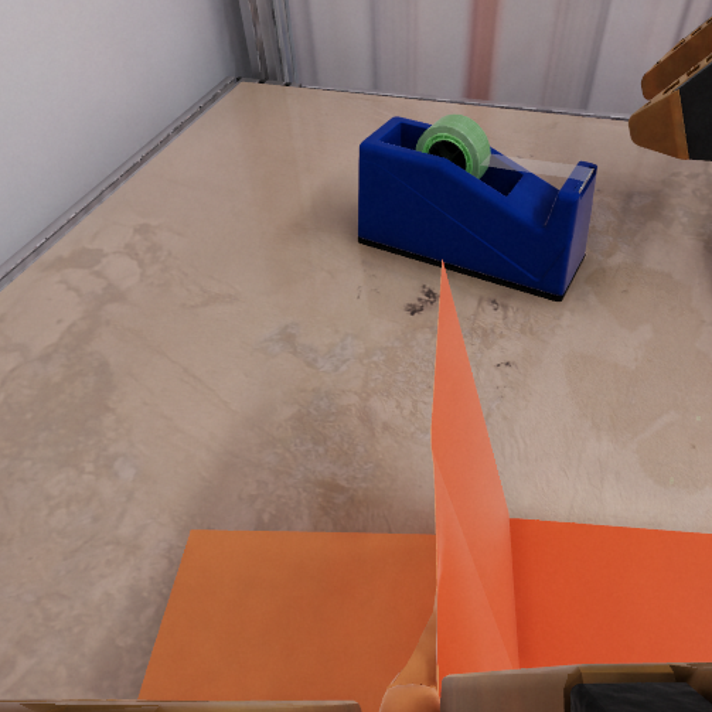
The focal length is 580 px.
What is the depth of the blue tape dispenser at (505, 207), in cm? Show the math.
Real size: about 15.2 cm
Endpoints: (358, 163), (588, 232)
Size in pixels = sqrt((588 - 358)^2 + (232 - 163)^2) = 240 px
Depth = focal length * real size / size in pixels = 580 * 15.2 / 240 = 36.7 cm
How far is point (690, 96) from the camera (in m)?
0.291
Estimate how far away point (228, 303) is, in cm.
36.7
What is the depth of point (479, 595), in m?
0.148
